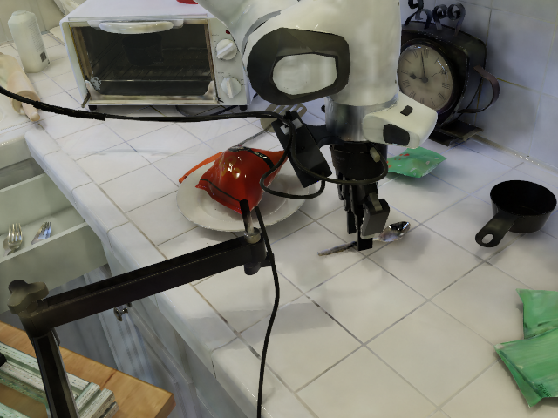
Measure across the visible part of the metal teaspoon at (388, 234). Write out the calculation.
Actual size ≈ 5.2 cm
Edges: (377, 240), (410, 224)
Apparent size = sqrt((410 - 377)^2 + (240 - 224)^2) = 37 px
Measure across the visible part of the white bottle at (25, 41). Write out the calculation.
Actual size ≈ 6.9 cm
Edges: (15, 45), (41, 37)
Apparent size = sqrt((41 - 15)^2 + (45 - 37)^2) = 27 px
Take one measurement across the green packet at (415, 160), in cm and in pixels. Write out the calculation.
Actual size ≈ 7.8 cm
Edges: (390, 156), (436, 165)
Apparent size = sqrt((436 - 390)^2 + (165 - 156)^2) = 47 px
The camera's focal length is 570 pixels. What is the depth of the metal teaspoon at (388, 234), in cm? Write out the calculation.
Distance = focal length * actual size / apparent size = 570 * 5.2 / 37 = 80.1 cm
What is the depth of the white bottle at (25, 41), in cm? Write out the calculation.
Distance = focal length * actual size / apparent size = 570 * 6.9 / 27 = 145.7 cm
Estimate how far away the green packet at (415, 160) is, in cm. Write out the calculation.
Distance = focal length * actual size / apparent size = 570 * 7.8 / 47 = 94.6 cm
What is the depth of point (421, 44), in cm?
97.1
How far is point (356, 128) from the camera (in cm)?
66.3
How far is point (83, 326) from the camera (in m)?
1.51
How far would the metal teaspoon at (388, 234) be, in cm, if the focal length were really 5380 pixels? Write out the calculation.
Distance = focal length * actual size / apparent size = 5380 * 5.2 / 37 = 756.1 cm
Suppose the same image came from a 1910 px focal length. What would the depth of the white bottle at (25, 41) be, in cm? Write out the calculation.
Distance = focal length * actual size / apparent size = 1910 * 6.9 / 27 = 488.1 cm
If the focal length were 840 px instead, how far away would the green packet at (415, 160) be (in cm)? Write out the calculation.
Distance = focal length * actual size / apparent size = 840 * 7.8 / 47 = 139.4 cm
